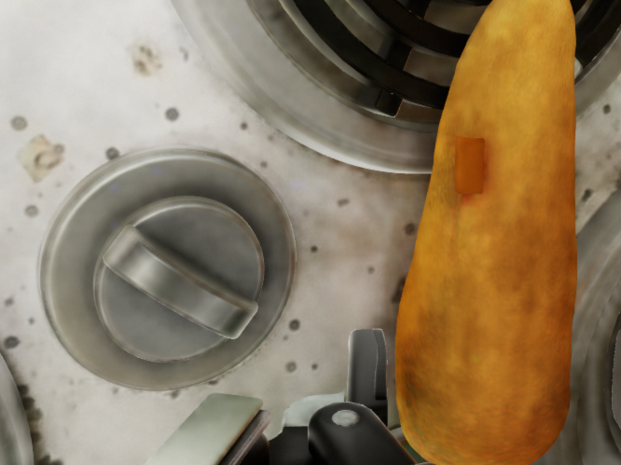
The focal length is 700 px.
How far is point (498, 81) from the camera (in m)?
0.129
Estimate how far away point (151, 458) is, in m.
0.098
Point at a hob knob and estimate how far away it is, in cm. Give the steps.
Location: (158, 283)
Edges: (99, 317), (257, 238)
Size in the image = √((257 - 99)² + (317 - 238)²) = 177 px
Actual size ≈ 3.4 cm
Depth = focal length · actual size / size in the image = 700 · 3.4 / 177 = 13.4 cm
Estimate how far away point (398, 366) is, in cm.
16.2
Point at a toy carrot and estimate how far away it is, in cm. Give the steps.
Location: (504, 220)
Edges: (420, 220), (575, 228)
Size in the image = √((575 - 420)² + (228 - 220)²) = 155 px
Actual size ≈ 3.1 cm
Depth = focal length · actual size / size in the image = 700 · 3.1 / 155 = 14.0 cm
